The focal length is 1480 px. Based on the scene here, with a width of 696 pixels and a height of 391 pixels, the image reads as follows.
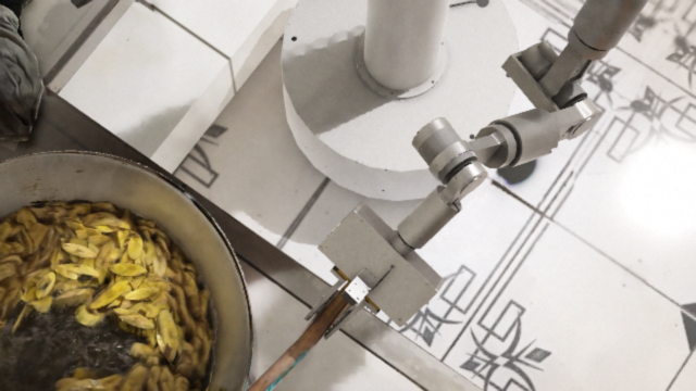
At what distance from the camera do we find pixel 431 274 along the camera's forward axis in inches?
82.22

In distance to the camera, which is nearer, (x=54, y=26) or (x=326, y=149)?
(x=54, y=26)

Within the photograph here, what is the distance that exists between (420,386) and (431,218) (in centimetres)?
48.0

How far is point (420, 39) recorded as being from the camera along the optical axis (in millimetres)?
2859

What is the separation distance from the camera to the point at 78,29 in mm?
2594

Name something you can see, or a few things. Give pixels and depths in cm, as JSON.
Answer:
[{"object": "long wooden spatula", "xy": [310, 343], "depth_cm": 213.7}, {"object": "banana chip", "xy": [132, 317], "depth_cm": 227.3}, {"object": "large pan", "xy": [218, 264], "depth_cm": 227.8}]

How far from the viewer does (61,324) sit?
7.510ft

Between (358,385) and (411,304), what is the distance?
1.245ft

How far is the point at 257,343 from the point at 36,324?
0.367 meters

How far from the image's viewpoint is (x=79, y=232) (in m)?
2.315

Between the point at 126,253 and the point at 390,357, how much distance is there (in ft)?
1.538

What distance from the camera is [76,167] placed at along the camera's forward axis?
231.0 centimetres

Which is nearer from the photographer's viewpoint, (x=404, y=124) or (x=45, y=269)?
(x=45, y=269)

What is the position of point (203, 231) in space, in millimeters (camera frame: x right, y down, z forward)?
(-222, 56, 2282)

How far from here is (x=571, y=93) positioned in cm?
222.8

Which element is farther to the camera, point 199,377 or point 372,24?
point 372,24

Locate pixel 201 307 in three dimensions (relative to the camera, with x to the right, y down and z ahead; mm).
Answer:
(-226, 174, 2289)

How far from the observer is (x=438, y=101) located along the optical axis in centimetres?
312.0
